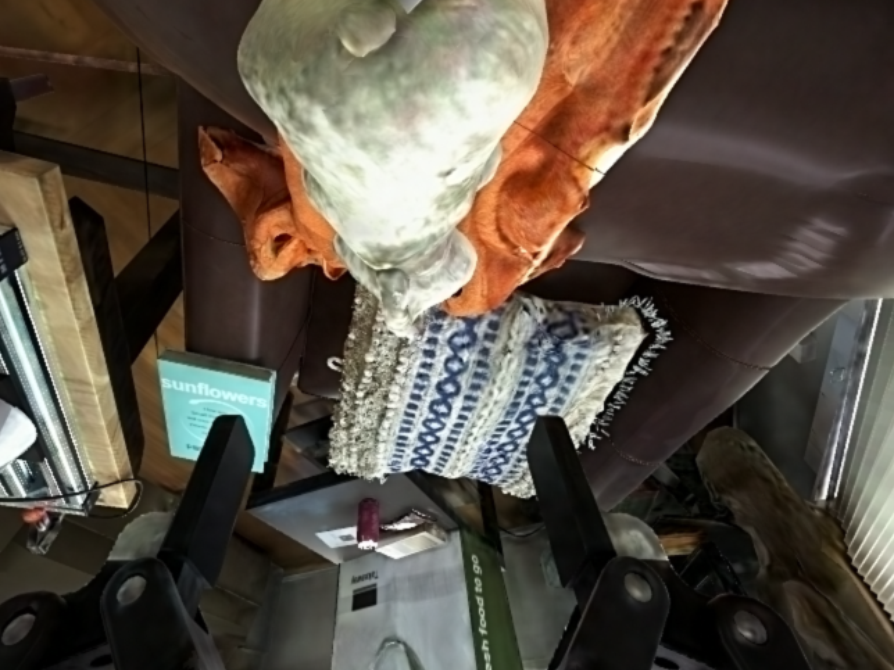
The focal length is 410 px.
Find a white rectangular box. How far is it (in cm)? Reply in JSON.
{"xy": [401, 548], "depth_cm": 136.6}
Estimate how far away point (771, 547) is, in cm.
107.6
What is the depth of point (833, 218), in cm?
27.4
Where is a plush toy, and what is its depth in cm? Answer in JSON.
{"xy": [382, 46], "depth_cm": 11.5}
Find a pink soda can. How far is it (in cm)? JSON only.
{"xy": [371, 525], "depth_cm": 119.5}
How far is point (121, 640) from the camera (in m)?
0.075
